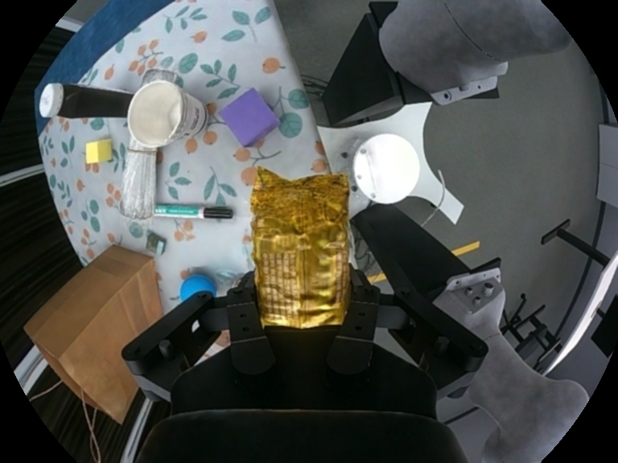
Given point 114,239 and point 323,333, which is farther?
point 114,239

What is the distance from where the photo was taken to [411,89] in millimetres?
246

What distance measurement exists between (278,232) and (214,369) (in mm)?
69

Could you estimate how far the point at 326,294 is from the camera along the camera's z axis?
0.12m

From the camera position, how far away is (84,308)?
0.621 feet

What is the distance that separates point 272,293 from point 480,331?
38.1 cm

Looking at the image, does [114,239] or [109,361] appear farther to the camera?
[114,239]

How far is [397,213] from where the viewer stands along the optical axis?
2.531 ft

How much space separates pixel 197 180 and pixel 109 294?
222 millimetres

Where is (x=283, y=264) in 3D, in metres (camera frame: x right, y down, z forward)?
(-0.013, 0.016, 0.112)

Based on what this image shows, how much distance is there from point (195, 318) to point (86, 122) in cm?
45.6

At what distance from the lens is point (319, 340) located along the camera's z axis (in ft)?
0.24

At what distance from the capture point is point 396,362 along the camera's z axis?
6.1cm

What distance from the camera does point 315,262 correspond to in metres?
0.11

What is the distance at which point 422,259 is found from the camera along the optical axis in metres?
0.50

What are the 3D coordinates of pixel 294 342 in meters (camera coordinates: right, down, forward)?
(-0.005, 0.040, 0.074)
